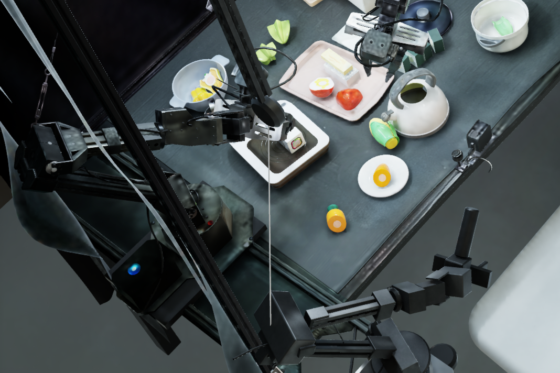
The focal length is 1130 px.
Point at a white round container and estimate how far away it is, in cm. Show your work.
Pixel: (486, 37)
Endpoints: (475, 32), (528, 14)
Apparent size = sqrt((528 - 475)^2 + (32 - 14)^2) = 56 px
Actual size: about 11.6 cm
Distance = focal length * actual size / apparent size = 1130 * 11.6 / 56 = 234.1 cm
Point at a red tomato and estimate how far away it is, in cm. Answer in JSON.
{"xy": [352, 96], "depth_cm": 229.6}
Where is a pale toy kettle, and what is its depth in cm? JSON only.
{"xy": [423, 119], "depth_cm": 219.0}
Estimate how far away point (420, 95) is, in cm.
228.6
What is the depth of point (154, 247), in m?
2.111
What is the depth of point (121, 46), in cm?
241.1
